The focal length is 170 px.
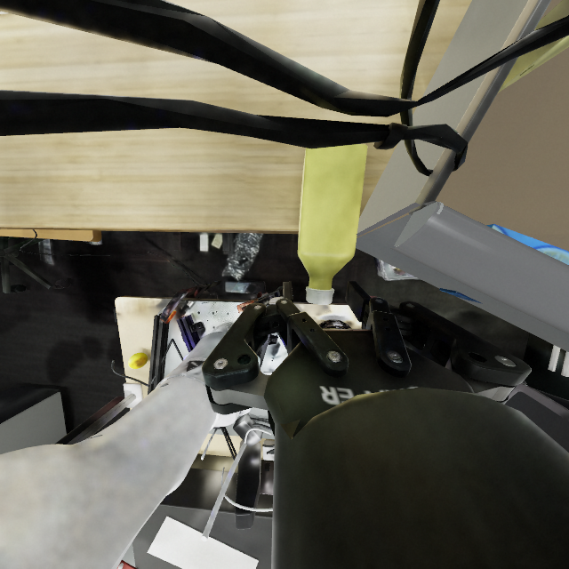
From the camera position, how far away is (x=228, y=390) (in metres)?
0.07

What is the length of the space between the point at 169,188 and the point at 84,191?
0.339ft

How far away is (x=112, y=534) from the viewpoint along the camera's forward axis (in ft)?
0.38

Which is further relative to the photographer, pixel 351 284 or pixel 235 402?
pixel 351 284

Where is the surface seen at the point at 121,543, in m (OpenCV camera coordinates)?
(-0.114, 0.181, 0.120)

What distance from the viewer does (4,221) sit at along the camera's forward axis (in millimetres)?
212

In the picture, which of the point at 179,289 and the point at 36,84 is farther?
the point at 179,289

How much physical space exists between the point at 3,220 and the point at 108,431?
287 millimetres

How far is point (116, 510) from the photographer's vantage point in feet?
0.39

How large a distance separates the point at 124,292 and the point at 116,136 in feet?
5.18

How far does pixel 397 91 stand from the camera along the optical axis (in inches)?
6.42

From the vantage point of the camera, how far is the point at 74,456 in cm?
11.5

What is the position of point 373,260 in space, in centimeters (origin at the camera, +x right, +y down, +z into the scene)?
(61.1, -16.1, 117.1)

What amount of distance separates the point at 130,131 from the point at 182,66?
0.279ft

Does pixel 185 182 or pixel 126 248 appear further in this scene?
pixel 126 248

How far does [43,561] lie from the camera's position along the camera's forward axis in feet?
0.27

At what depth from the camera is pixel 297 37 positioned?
163 mm
